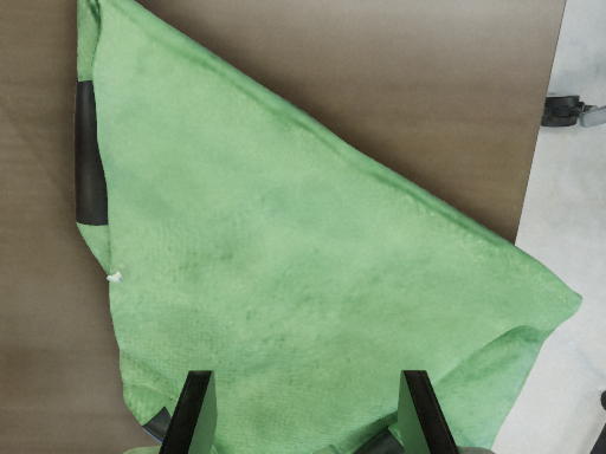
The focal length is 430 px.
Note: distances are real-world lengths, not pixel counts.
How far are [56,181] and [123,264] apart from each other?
0.128 ft

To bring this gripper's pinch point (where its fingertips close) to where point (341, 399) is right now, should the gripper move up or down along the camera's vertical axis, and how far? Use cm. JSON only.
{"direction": "down", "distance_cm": 1.9}

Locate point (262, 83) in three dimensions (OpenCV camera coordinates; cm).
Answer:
(-1.4, -4.8, 14.6)

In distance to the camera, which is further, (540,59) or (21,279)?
(21,279)

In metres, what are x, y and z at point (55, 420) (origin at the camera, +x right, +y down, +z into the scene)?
(-0.112, 0.087, 0.196)

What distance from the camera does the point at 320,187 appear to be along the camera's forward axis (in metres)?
0.146

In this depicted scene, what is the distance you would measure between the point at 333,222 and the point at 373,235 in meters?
0.015

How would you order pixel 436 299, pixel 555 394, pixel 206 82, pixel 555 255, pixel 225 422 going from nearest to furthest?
pixel 206 82 → pixel 436 299 → pixel 225 422 → pixel 555 255 → pixel 555 394

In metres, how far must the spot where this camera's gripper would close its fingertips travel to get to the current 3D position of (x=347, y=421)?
0.048

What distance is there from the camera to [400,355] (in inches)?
6.69

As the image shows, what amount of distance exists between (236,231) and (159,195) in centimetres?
2.9

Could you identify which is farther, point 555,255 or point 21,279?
point 555,255

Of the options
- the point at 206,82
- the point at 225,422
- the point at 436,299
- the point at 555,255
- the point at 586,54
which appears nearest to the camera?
the point at 206,82

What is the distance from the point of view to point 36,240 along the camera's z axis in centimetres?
16.6

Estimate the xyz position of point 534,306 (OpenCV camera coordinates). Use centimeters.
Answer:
(8.6, 3.0, 16.2)

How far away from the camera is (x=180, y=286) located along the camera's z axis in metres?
0.161

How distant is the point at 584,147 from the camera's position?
857mm

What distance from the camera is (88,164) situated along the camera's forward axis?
14.6cm

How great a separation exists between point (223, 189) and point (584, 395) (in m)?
1.225

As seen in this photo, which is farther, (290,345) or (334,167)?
(290,345)

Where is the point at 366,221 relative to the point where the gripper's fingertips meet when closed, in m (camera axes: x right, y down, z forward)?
(0.021, -0.053, 0.011)

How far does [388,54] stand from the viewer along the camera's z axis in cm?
14.2

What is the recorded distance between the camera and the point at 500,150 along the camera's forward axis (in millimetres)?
153

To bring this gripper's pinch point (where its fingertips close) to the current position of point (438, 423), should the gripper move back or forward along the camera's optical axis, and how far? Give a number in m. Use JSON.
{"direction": "back", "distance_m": 0.030}

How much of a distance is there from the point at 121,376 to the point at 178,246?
7.4 centimetres

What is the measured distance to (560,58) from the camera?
80.4 cm

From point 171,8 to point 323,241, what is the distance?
0.301ft
